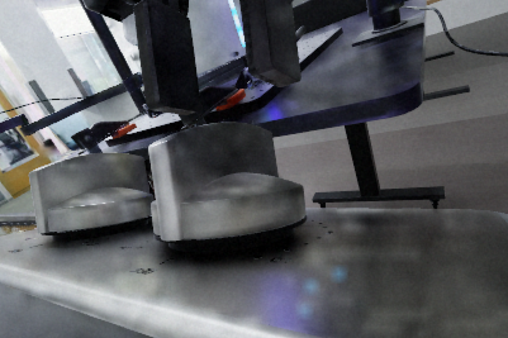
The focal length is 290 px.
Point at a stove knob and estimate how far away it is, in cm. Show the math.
Position in the image: (63, 193)
Edge pixels: (33, 199), (148, 182)
Size in pixels = sqrt((148 - 33)^2 + (199 - 182)^2) = 116 px
Actual size ≈ 5.2 cm
Distance = focal length * actual size / size in pixels = 290 * 5.2 / 116 = 13.0 cm
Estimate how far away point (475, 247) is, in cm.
6.0
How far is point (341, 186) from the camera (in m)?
1.756
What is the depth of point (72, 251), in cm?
10.2
